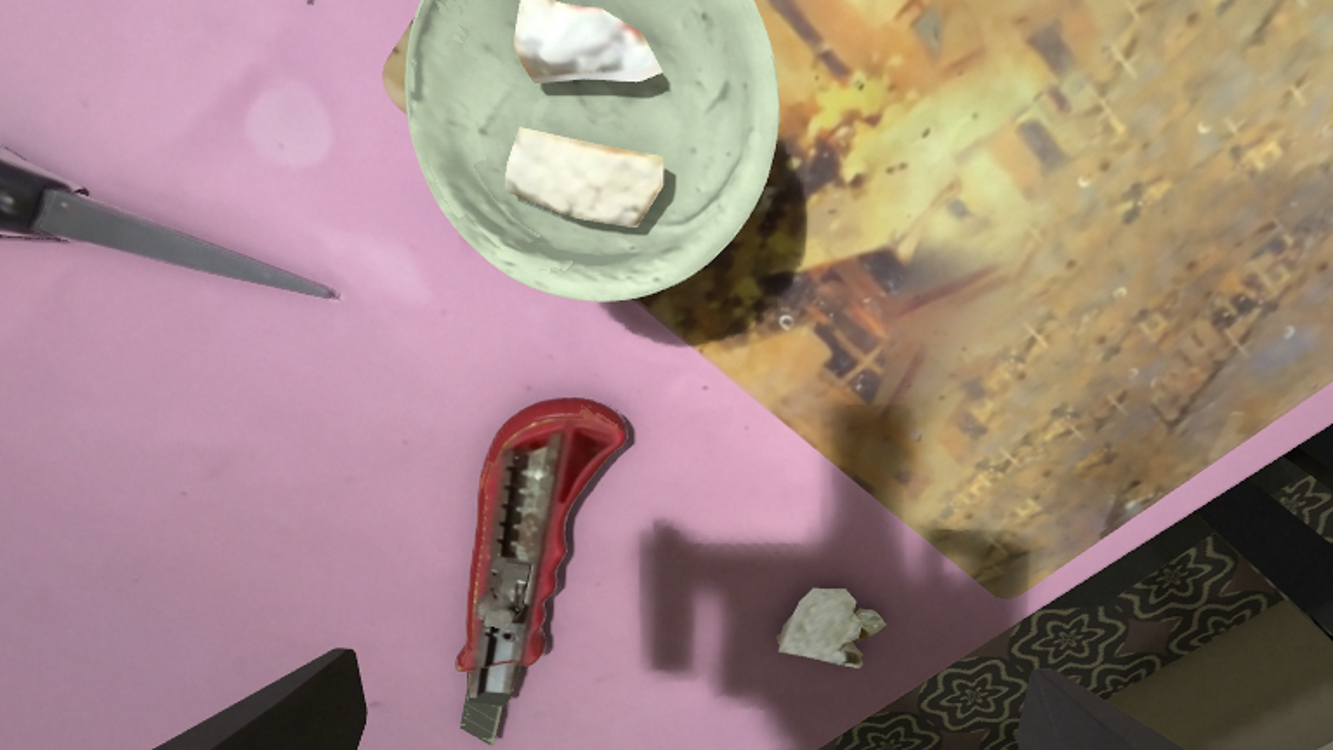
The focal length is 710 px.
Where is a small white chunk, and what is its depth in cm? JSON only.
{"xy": [584, 46], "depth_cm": 14.0}
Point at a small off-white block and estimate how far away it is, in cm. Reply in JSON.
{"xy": [590, 165], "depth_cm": 14.9}
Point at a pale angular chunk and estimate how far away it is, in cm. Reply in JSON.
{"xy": [830, 641], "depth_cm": 31.3}
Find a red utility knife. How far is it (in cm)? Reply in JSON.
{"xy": [514, 521], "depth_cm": 28.1}
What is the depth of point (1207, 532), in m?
0.947
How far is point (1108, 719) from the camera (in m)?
0.085
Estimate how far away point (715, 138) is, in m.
0.158
